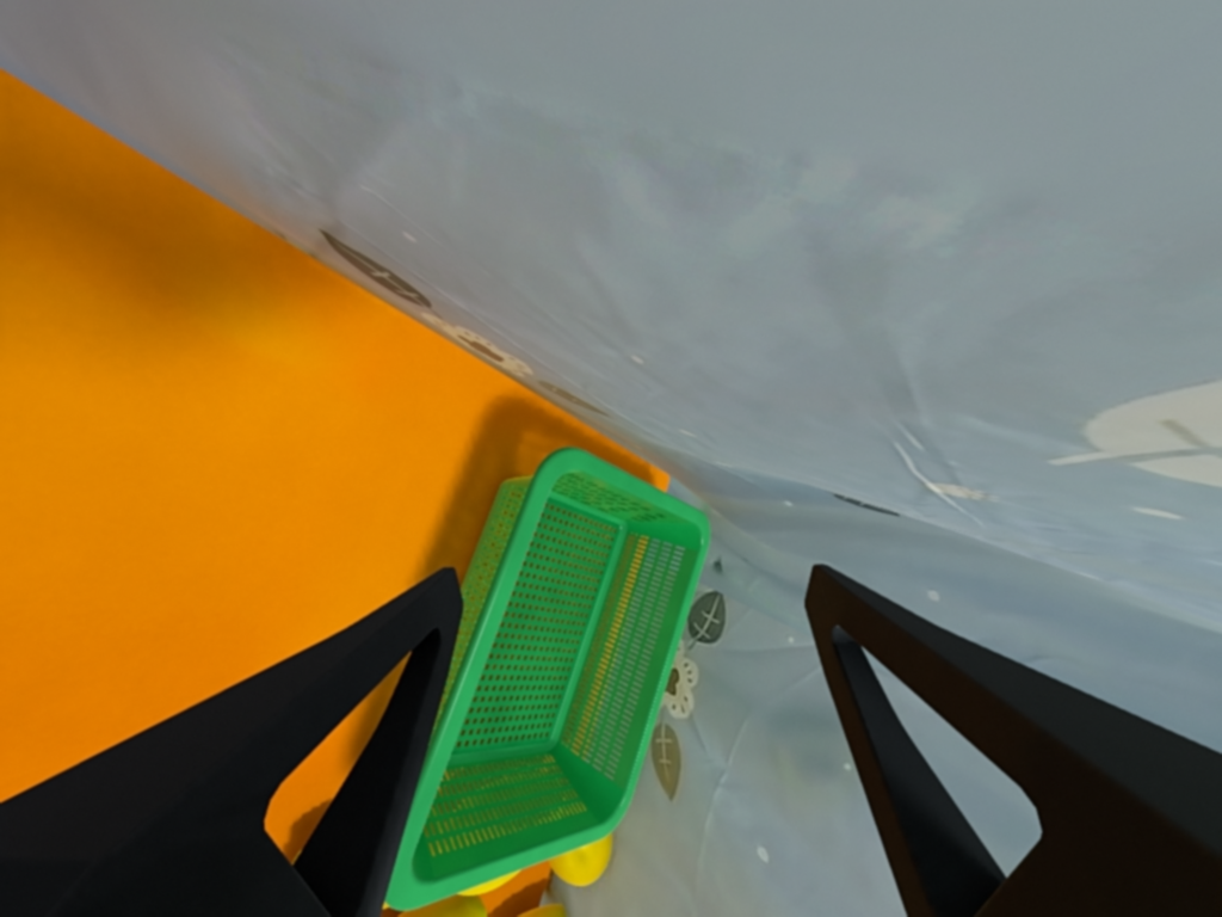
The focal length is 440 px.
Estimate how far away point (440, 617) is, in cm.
10.3
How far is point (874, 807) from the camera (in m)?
0.087
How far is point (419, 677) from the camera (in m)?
0.098
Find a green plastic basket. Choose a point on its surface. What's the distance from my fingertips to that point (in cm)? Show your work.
Where the fingertips would meet: pixel (632, 585), depth ≈ 11.5 cm
Green plastic basket: pixel (561, 472), depth ≈ 34.8 cm
Forward = object depth − fingertip depth = 34.8 − 11.5 = 23.3 cm
Right of the fingertips ≈ -4.4 cm
Down from the fingertips ≈ -2.2 cm
Distance = √(forward² + right² + down²) = √(23.3² + (-4.4)² + (-2.2)²) = 23.8 cm
